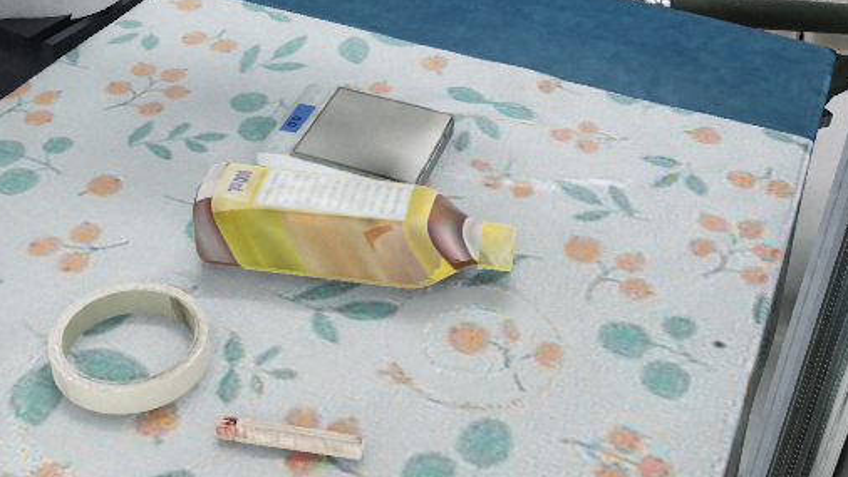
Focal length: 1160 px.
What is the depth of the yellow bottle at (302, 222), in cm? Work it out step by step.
Physical span ≈ 18.5 cm
Opposite edges: (193, 210), (480, 244)
Apparent span = √((480 - 193)² + (244 - 210)²) = 289 px
Distance from the camera = focal length × physical span / apparent span = 1160 × 18.5 / 289 = 74.3 cm
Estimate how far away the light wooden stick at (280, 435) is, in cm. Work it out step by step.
Physical span ≈ 8.4 cm
Opposite edges: (216, 426), (363, 448)
Apparent span = √((363 - 216)² + (448 - 426)²) = 149 px
Distance from the camera = focal length × physical span / apparent span = 1160 × 8.4 / 149 = 65.4 cm
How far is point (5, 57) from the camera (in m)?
1.033
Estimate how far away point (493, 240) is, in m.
0.752
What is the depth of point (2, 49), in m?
1.029
